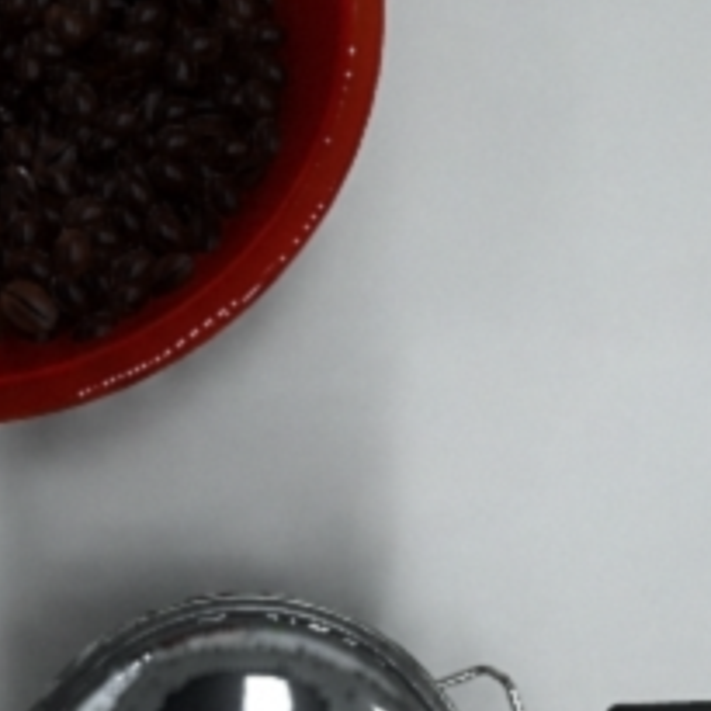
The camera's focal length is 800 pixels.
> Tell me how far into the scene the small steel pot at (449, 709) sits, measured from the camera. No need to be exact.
about 16 centimeters
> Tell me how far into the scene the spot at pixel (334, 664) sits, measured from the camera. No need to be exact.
about 15 centimeters
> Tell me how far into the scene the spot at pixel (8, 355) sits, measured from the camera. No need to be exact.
about 16 centimeters
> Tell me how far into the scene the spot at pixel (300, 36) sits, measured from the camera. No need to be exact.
about 18 centimeters
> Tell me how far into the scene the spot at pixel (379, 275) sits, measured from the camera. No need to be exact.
about 21 centimeters
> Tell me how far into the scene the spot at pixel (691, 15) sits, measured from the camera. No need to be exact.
about 23 centimeters
